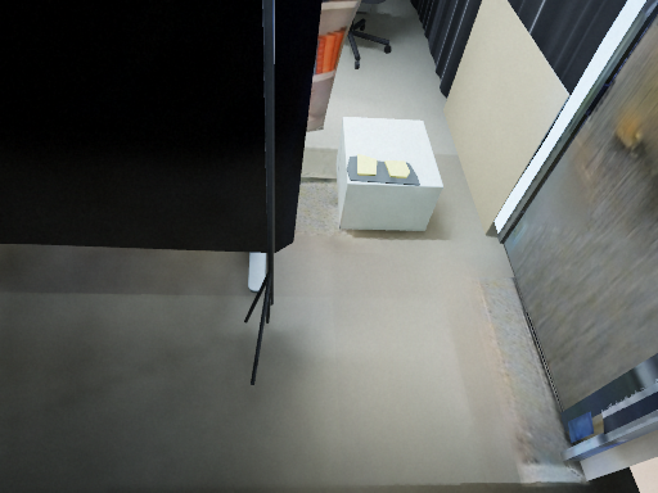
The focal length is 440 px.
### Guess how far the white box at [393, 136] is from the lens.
2.19 m

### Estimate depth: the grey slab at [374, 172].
1.98 m

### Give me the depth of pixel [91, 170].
1.27 m

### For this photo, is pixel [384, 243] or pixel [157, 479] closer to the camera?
pixel [157, 479]

